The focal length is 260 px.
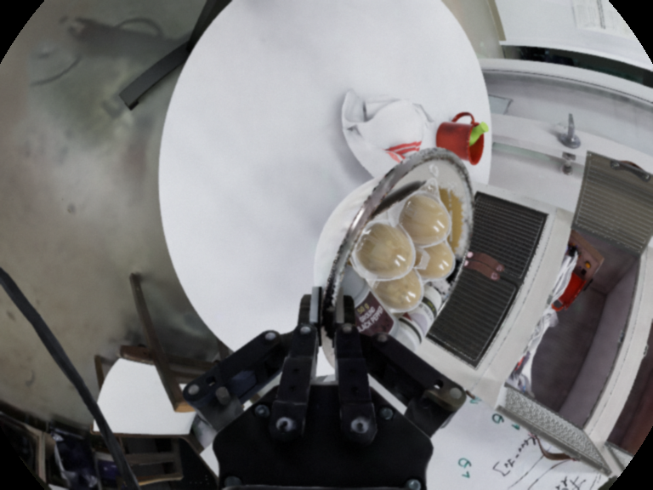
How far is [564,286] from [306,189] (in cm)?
56.9

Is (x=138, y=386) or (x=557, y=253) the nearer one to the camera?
(x=557, y=253)

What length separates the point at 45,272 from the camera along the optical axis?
22.16 inches

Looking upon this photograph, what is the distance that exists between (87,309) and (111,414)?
1.492 feet

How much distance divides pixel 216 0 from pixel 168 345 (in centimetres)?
132.9

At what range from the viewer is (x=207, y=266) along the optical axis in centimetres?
28.8

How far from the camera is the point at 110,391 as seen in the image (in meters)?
0.515

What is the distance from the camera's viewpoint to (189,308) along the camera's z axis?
1.037m

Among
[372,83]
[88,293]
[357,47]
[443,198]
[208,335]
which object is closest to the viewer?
[443,198]

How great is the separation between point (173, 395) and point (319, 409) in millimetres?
591

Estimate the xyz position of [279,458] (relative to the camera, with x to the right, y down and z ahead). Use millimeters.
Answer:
(-17, 75, 68)

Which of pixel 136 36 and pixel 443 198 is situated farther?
pixel 136 36

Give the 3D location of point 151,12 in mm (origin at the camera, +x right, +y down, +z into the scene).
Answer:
(-628, -836, 493)

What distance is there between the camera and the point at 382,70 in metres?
0.337

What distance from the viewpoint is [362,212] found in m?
0.130

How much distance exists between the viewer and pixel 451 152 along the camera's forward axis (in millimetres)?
167

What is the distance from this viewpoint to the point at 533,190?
0.794 metres
